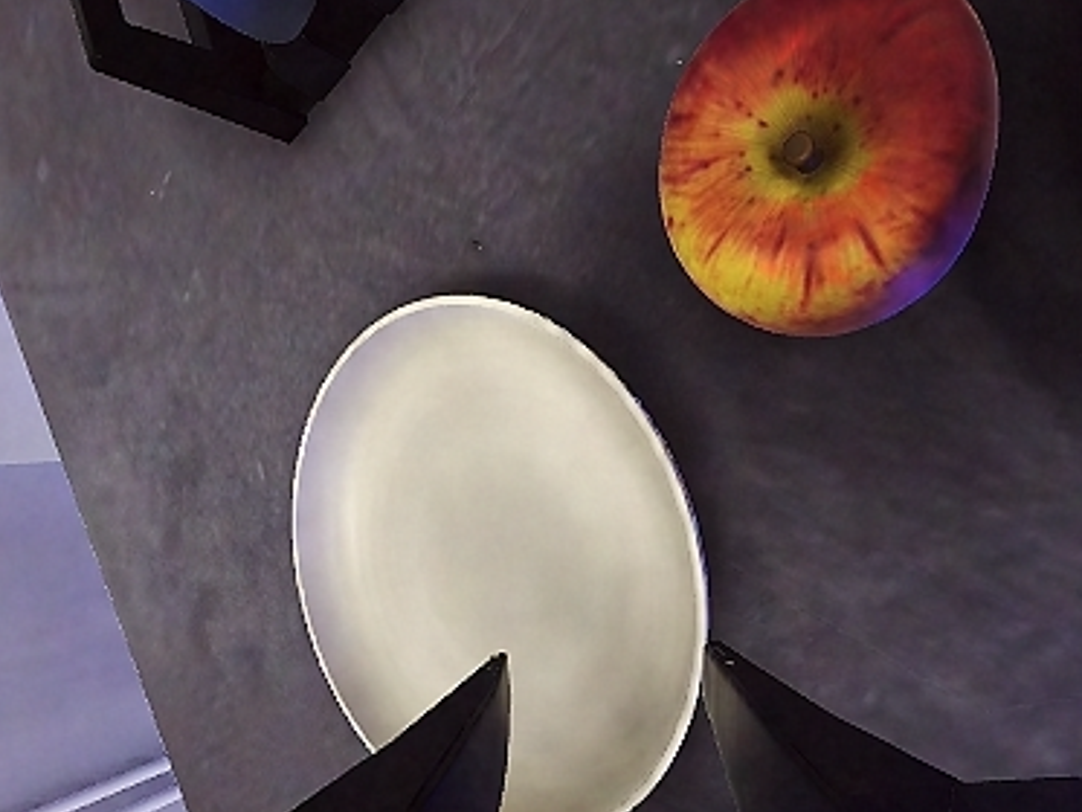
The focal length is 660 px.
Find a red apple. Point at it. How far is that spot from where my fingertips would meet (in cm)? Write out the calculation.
Where the fingertips would meet: pixel (604, 677), depth ≈ 13.2 cm
Red apple: pixel (810, 158), depth ≈ 12.2 cm
Forward = object depth - fingertip depth = 12.2 - 13.2 = -1.0 cm
Right of the fingertips ≈ 3.8 cm
Down from the fingertips ≈ -9.9 cm
Total distance = sqrt(forward^2 + right^2 + down^2) = sqrt((-1.0)^2 + 3.8^2 + (-9.9)^2) = 10.7 cm
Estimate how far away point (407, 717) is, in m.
0.288
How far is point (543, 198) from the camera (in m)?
0.229
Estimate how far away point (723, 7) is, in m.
0.187
